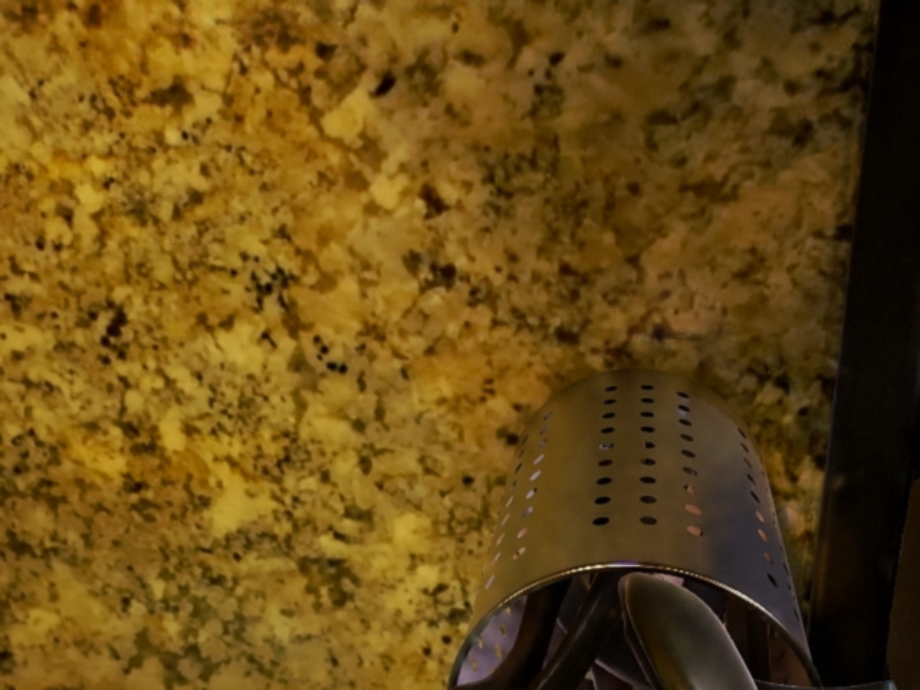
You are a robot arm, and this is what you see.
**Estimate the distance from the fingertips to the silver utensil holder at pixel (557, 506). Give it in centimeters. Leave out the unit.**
27.8

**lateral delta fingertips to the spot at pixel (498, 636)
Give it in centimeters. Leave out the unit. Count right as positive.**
+1.9

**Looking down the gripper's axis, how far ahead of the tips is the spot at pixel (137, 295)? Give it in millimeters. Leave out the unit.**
400

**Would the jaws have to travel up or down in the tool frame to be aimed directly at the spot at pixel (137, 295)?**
down

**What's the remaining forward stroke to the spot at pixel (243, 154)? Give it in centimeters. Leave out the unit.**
39.3

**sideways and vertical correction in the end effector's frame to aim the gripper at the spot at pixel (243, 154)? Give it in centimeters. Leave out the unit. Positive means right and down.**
(-9.4, +4.5)

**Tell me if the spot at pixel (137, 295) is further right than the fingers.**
No

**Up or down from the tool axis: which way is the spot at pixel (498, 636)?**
down

